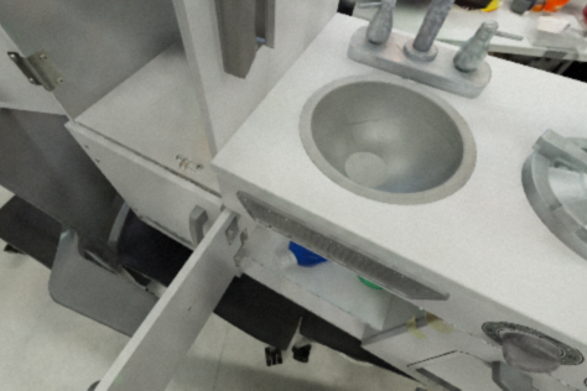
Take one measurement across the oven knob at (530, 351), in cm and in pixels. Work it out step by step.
Real size ≈ 2.5 cm
Opposite edges: (527, 371), (533, 337)
Apparent size = sqrt((533 - 527)^2 + (371 - 337)^2) = 35 px
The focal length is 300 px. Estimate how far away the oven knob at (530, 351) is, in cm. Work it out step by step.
Distance from the camera = focal length * real size / apparent size = 300 * 2.5 / 35 = 21.4 cm
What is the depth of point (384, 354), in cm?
46.8
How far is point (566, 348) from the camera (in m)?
0.21
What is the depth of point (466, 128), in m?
0.29
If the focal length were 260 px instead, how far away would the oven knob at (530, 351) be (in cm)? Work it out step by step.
Distance from the camera = focal length * real size / apparent size = 260 * 2.5 / 35 = 18.6 cm
